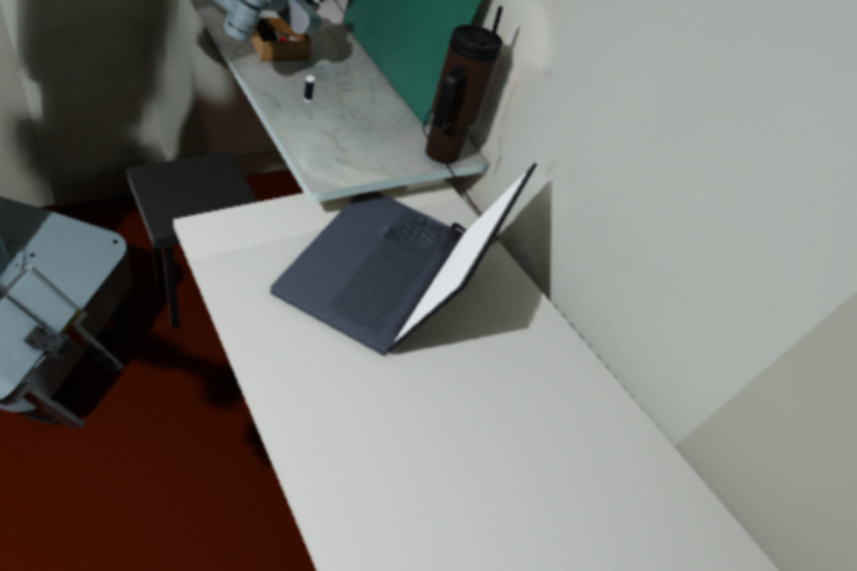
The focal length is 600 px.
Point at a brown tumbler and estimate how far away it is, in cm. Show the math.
Location: (456, 103)
Edge pixels: (434, 96), (480, 110)
Size in the image = sqrt((480 - 434)**2 + (110 - 96)**2) = 48 px
Physical size ~ 9.8 cm
Depth = focal length * physical size / size in the image = 600 * 9.8 / 48 = 122.5 cm
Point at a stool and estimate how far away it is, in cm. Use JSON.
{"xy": [184, 189], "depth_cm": 166.9}
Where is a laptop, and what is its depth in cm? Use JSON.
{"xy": [411, 259], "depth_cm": 117.5}
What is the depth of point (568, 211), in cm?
114.4
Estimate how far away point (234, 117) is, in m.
2.239
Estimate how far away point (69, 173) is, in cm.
211.1
